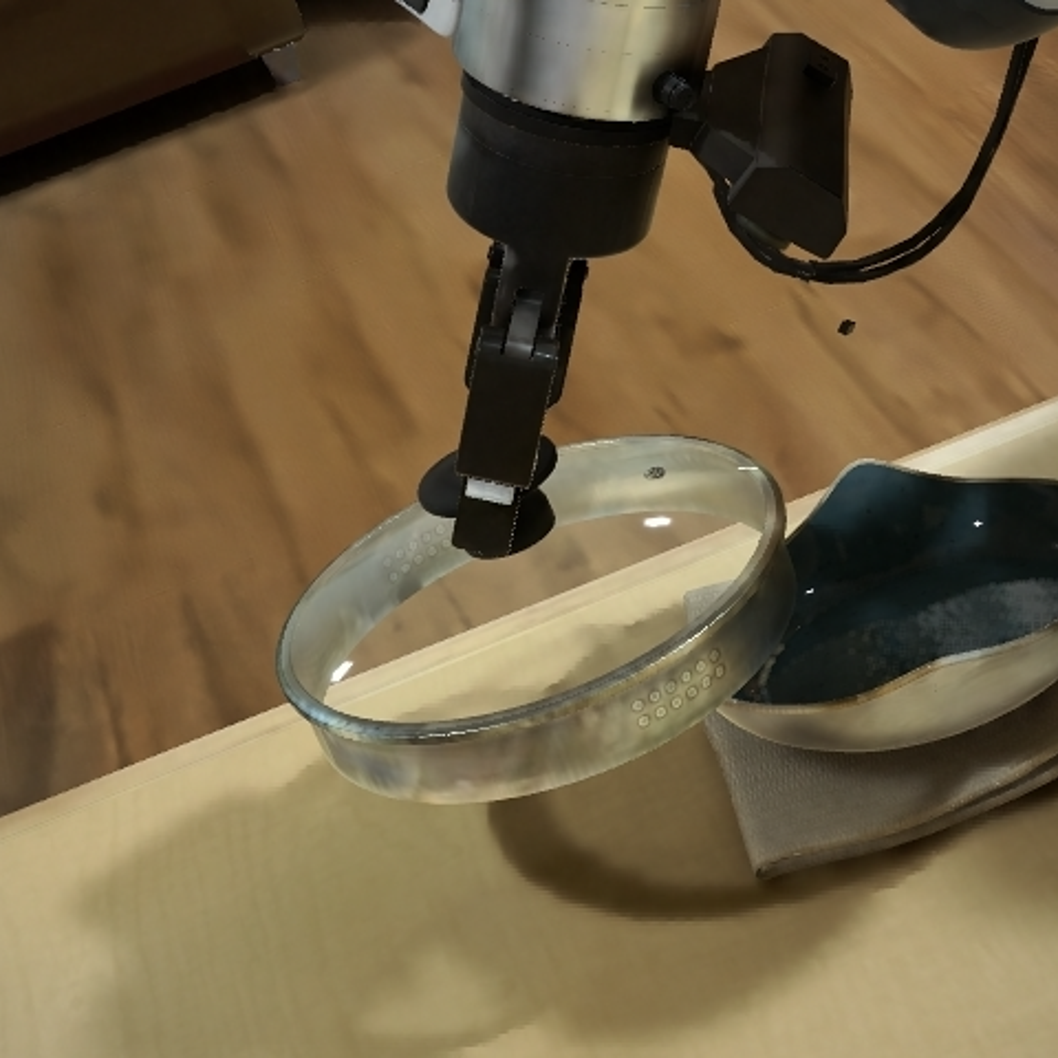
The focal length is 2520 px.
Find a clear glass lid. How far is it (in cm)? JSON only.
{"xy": [640, 646], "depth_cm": 88.8}
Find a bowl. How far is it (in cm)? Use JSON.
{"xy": [902, 664], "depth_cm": 100.2}
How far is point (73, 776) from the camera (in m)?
2.55
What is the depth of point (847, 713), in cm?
93.4
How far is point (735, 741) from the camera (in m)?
1.02
